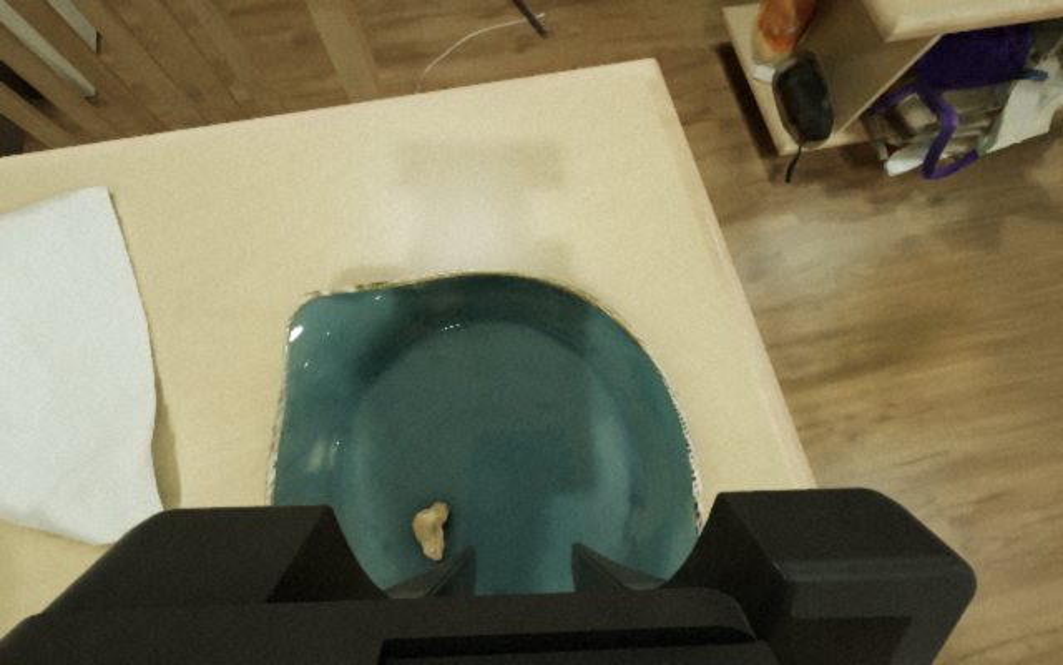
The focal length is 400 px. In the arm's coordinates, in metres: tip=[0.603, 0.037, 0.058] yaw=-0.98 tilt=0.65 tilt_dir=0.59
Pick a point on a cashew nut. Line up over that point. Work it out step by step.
Cashew nut: pixel (434, 546)
Where the gripper would land: (523, 527)
Error right in the picture ≈ -0.038 m
Error up in the picture ≈ -0.003 m
Picture right, in the arm's axes = (cos(yaw), sin(yaw)) = (cos(-0.98), sin(-0.98)) = (0.557, -0.830)
Picture up, in the arm's axes = (-sin(yaw), cos(yaw)) = (0.830, 0.557)
Move = error right × picture right + error up × picture up = -0.038 × (0.557, -0.830) + (-0.003) × (0.830, 0.557) = (-0.024, 0.030) m
Target = tip + move = (0.603, 0.037) + (-0.024, 0.030) = (0.579, 0.067) m
Length of the move = √((-0.024)² + 0.030²) = 0.038 m
Lined up before moving (within 0.02 m)? 0.038 ≥ 0.02, so no
